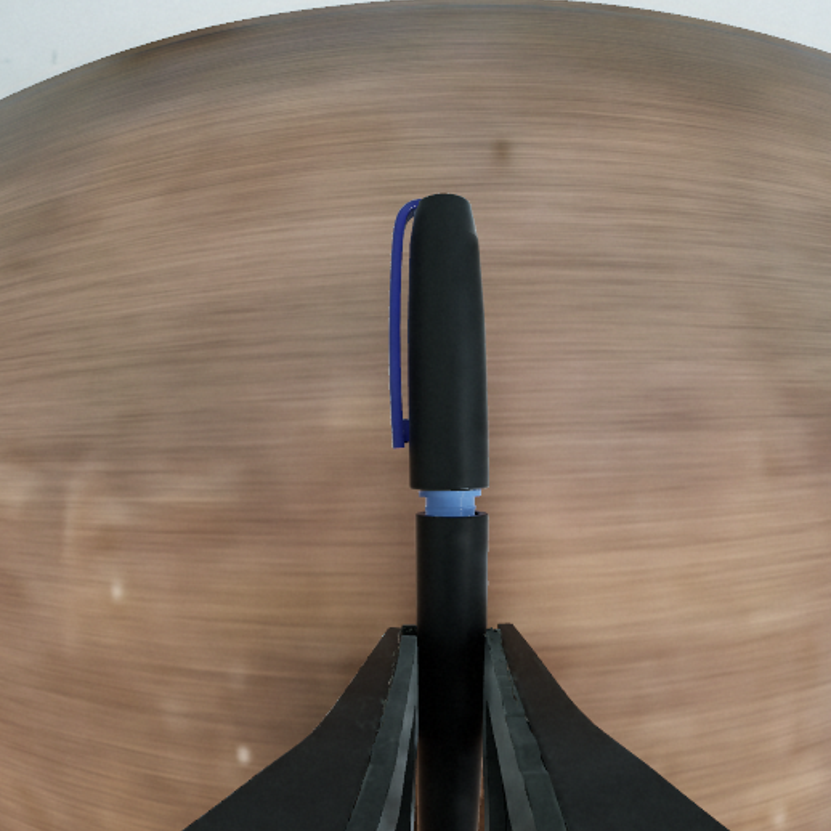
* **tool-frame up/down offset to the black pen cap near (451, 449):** up: 36mm
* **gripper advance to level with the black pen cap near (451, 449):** 10mm
